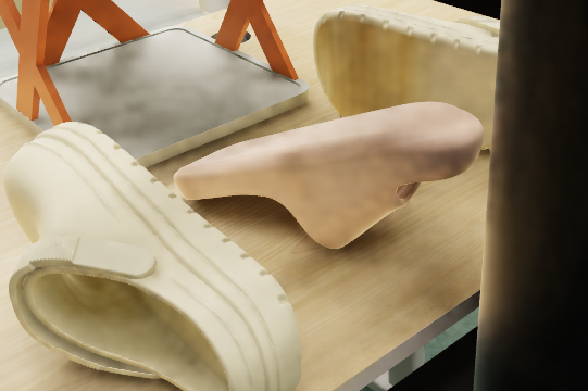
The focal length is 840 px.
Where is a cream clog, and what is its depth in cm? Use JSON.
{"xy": [103, 229], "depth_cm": 49.7}
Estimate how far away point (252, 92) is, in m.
0.835
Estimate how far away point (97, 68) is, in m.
0.904
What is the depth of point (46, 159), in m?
0.544
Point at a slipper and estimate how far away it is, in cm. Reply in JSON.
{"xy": [337, 159], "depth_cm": 55.8}
